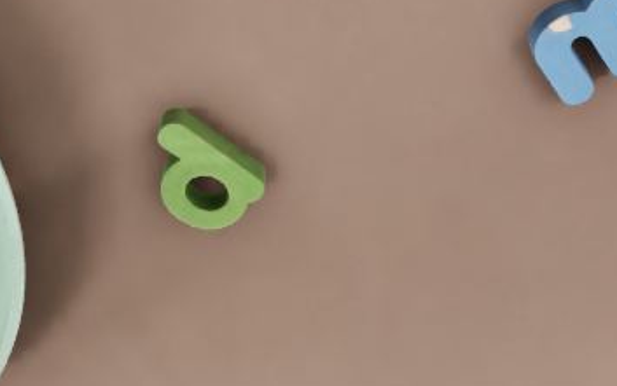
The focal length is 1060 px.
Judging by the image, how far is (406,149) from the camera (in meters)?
0.282

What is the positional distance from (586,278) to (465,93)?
0.074m

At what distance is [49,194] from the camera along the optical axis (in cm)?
28.9

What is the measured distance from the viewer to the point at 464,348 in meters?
0.323

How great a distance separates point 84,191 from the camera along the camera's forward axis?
28.9cm

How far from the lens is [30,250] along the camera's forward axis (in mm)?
301

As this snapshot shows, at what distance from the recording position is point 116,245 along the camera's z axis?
0.983 ft

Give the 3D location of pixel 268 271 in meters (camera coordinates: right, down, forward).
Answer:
(-0.012, 0.023, 0.305)

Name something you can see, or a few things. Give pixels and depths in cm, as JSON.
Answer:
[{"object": "green letter", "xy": [189, 142], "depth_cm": 27.1}]

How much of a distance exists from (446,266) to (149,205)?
8.6 centimetres

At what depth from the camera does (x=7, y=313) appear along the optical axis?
0.905 feet

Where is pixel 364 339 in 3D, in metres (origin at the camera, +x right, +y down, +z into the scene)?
(0.017, 0.045, 0.321)

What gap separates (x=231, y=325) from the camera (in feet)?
1.041

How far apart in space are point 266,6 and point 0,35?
0.066m
